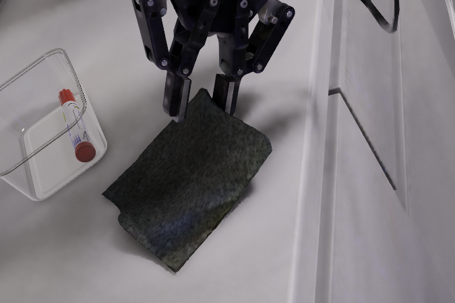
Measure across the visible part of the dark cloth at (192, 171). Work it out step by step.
Real size ~ 12.2 cm
Edge pixels: (134, 238), (238, 119)
Size in pixels = sqrt((238 - 134)**2 + (238 - 119)**2) = 158 px
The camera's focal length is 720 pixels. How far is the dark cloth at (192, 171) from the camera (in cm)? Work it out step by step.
Depth = focal length * real size / size in pixels = 720 * 12.2 / 158 = 55.6 cm
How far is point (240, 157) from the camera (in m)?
0.539
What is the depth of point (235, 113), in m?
0.622
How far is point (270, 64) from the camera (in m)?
0.648
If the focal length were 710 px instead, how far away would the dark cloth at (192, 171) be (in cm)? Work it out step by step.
Depth = focal length * real size / size in pixels = 710 * 12.2 / 158 = 54.8 cm
